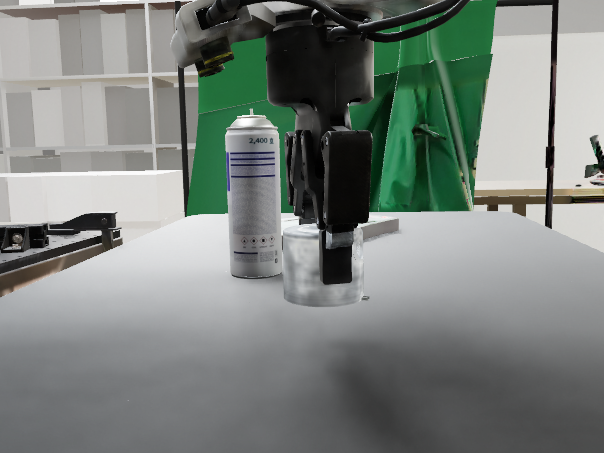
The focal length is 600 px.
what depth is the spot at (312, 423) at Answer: Approximately 32.1 centimetres.
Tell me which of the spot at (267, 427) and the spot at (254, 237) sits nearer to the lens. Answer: The spot at (267, 427) is closer to the camera.
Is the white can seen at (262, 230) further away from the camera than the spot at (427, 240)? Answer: No
